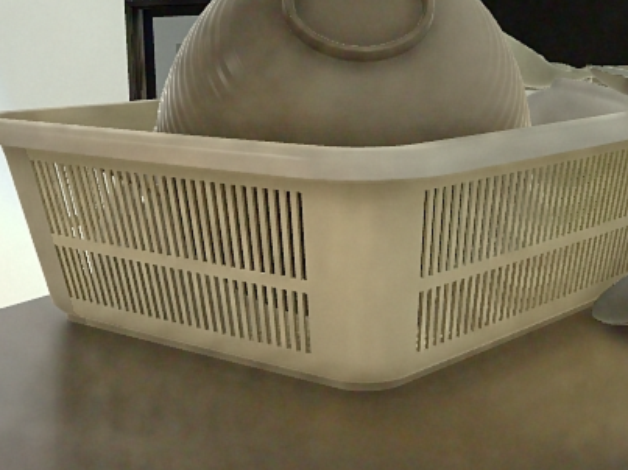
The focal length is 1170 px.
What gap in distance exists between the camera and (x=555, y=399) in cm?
46.0

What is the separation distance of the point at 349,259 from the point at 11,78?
1.823m

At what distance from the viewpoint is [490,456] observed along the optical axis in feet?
1.321

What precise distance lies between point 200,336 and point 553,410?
15.8 cm

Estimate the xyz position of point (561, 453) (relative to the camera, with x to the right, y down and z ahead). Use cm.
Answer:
(8.5, 7.5, 40.4)

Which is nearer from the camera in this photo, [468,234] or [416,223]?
[416,223]

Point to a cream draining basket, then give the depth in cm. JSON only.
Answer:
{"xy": [348, 257], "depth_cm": 44.2}

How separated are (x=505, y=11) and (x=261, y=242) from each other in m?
0.486

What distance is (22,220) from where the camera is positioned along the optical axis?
219.3cm

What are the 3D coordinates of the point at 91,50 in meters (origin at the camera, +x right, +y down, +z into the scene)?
(-0.388, -0.322, 2.029)

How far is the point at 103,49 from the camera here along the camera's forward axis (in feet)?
6.601

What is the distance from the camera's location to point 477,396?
18.32 inches

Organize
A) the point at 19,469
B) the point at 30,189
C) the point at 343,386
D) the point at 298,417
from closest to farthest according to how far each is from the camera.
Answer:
1. the point at 19,469
2. the point at 298,417
3. the point at 343,386
4. the point at 30,189

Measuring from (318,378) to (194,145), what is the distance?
0.110m

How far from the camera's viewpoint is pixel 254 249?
47.3 cm

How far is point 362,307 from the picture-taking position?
17.73 inches

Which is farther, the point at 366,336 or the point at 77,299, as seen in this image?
the point at 77,299

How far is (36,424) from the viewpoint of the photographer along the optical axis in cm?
44.4
